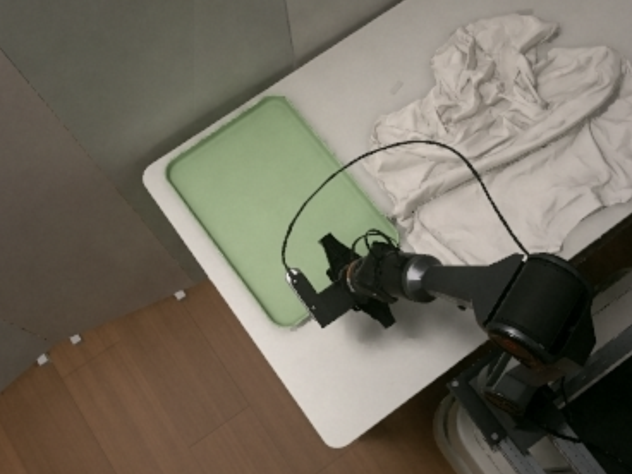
Operator: How far off is the point at (170, 387) from whoever took this picture?
1) 4.0 meters 2) 1.9 meters
Robot: 2
Operator: Find the distance between the point at (581, 416) and the camera.
1) 5.0 meters 2) 2.3 meters 3) 1.1 meters
Robot: 3
Operator: Looking at this photo, is the point at (430, 129) or the point at (60, 455) farther from where the picture was taken?
1) the point at (430, 129) 2) the point at (60, 455)
Robot: 2
Operator: If I'm looking through this camera, how far away is the point at (478, 76)?
1) 2.1 meters 2) 0.8 meters 3) 1.3 meters
Robot: 3
Operator: What's the camera's distance to the point at (404, 191)?
1) 1.3 meters 2) 0.7 meters
Robot: 1
Operator: How far is the point at (330, 136) from me, looking through this camera?
1) 0.8 meters 2) 2.0 meters 3) 1.3 meters 4) 3.2 meters
Robot: 3
